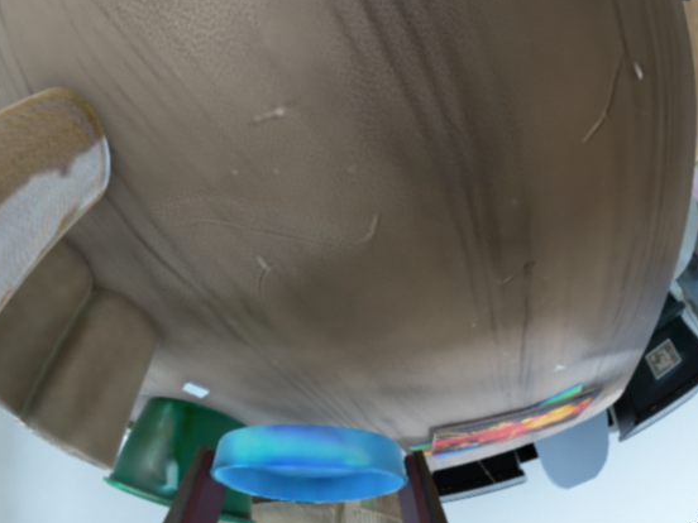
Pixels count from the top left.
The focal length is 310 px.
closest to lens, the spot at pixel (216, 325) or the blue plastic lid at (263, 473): blue plastic lid at (263, 473)
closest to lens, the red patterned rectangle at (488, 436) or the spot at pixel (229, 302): spot at pixel (229, 302)
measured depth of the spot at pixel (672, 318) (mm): 900
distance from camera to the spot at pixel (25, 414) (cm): 8.0
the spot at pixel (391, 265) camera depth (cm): 13.7
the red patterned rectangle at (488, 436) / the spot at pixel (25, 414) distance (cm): 39.5
